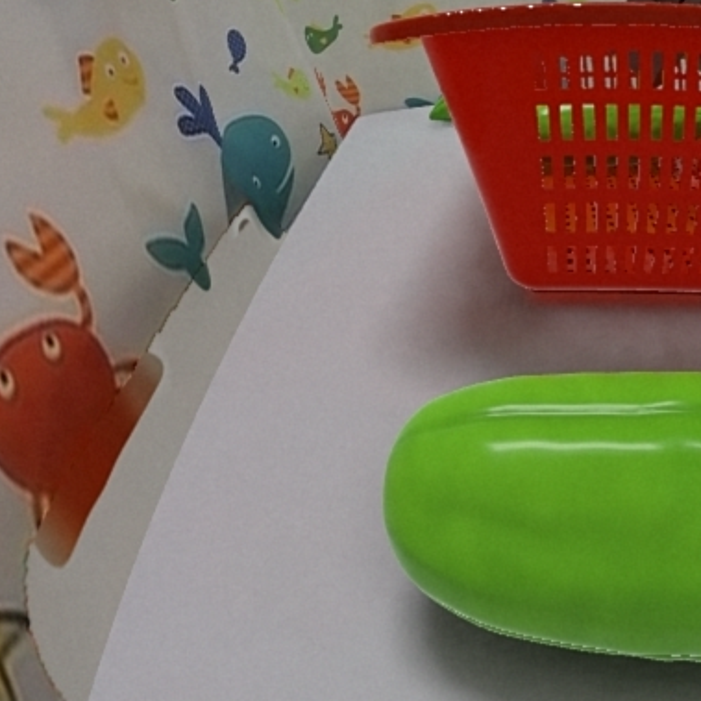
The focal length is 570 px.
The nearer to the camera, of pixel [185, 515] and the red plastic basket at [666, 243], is pixel [185, 515].
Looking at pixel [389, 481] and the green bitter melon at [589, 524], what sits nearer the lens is the green bitter melon at [589, 524].
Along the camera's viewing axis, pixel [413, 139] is 55.2 centimeters out.
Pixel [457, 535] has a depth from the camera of 7.6 centimeters.
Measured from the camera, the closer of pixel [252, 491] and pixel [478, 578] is pixel [478, 578].
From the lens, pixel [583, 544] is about 6.8 centimeters away.
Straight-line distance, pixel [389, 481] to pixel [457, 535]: 1.6 centimeters.
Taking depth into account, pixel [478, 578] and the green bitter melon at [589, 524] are 1.8 centimeters apart.
